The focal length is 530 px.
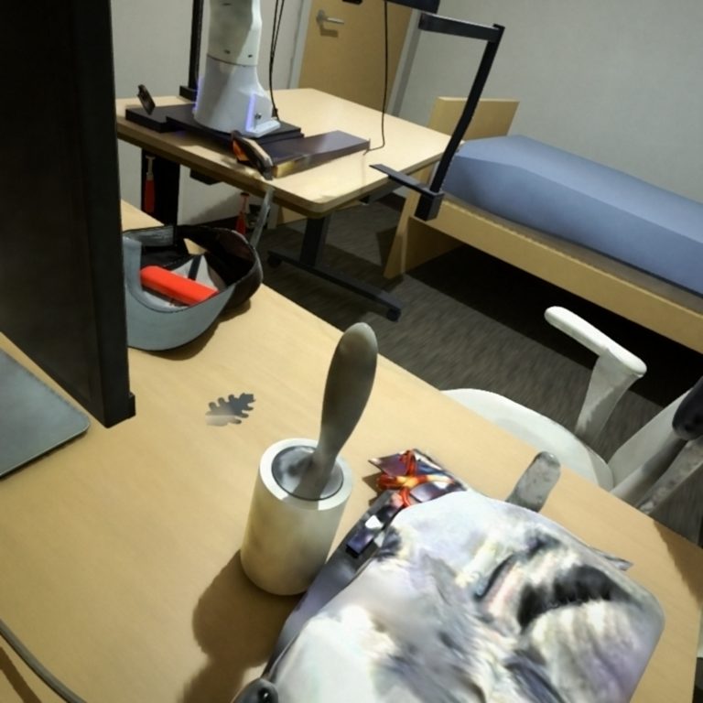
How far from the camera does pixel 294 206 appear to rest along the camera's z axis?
3.711 ft

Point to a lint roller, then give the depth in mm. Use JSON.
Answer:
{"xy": [297, 492], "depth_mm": 350}

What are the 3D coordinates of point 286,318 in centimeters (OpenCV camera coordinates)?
(-8.9, -4.6, 72.7)

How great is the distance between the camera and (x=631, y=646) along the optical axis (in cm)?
35.4

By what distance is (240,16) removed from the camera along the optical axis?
1.10 meters

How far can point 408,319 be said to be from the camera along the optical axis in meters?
2.42

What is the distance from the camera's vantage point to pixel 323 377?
63.7 cm

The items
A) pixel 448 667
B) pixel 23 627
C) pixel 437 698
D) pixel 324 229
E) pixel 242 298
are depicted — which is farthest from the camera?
pixel 324 229

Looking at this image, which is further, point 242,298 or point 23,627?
point 242,298

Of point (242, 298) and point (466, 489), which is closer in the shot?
point (466, 489)

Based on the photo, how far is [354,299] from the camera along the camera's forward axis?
245.4cm

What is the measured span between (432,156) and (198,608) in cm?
160.5

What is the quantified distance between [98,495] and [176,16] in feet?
6.59

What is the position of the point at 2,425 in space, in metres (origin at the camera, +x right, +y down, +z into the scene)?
(-0.304, 0.064, 0.461)

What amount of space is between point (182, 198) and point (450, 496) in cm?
219.5

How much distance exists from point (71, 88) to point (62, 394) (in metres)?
0.40

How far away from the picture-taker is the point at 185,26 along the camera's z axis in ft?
6.36

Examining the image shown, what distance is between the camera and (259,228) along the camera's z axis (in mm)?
1146
